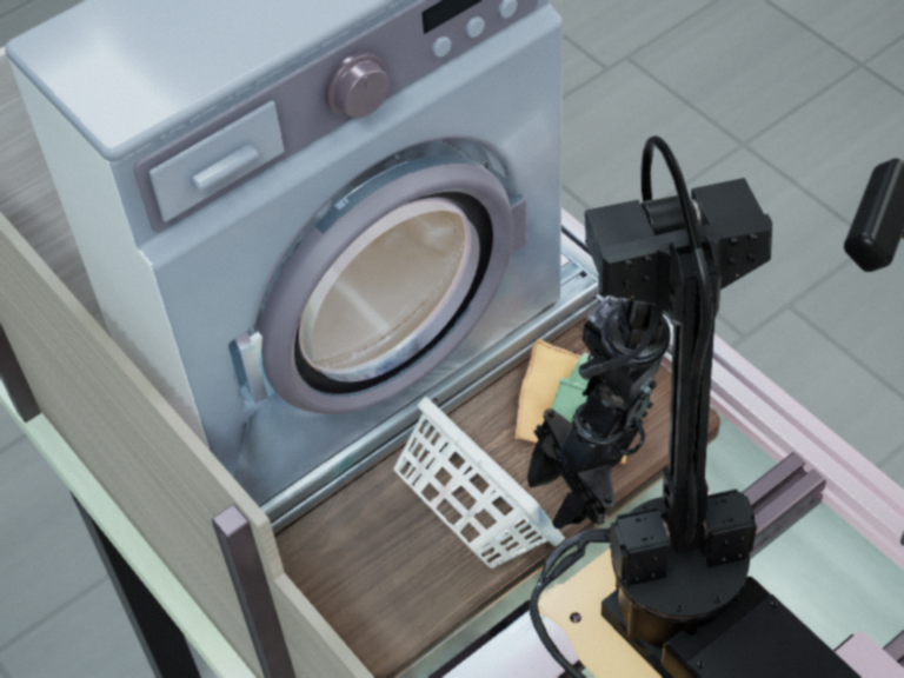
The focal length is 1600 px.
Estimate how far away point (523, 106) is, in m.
1.261
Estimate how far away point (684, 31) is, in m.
3.030
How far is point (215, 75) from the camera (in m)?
1.065
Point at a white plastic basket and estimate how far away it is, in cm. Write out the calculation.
Position in the image: (490, 537)
Endpoints: (411, 433), (528, 550)
Apparent size = sqrt((528 - 411)^2 + (550 - 433)^2) = 165 px
Real size ≈ 14.0 cm
Distance = focal length * real size / apparent size = 1600 * 14.0 / 165 = 135.8 cm
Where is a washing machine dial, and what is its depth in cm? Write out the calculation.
Position in the image: (370, 88)
Endpoints: (333, 111), (382, 62)
Apparent size = sqrt((382 - 333)^2 + (111 - 62)^2) = 69 px
Real size ≈ 4.9 cm
Distance = focal length * real size / apparent size = 1600 * 4.9 / 69 = 113.6 cm
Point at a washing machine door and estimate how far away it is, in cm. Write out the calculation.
Position in the image: (391, 233)
Endpoints: (299, 408), (475, 161)
Apparent size = sqrt((475 - 299)^2 + (408 - 161)^2) = 303 px
Real size ≈ 24.1 cm
Distance = focal length * real size / apparent size = 1600 * 24.1 / 303 = 127.3 cm
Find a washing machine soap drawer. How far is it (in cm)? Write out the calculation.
Position in the image: (225, 155)
Endpoints: (156, 197), (278, 125)
Apparent size = sqrt((278 - 156)^2 + (197 - 125)^2) = 142 px
Real size ≈ 9.9 cm
Distance = focal length * real size / apparent size = 1600 * 9.9 / 142 = 111.5 cm
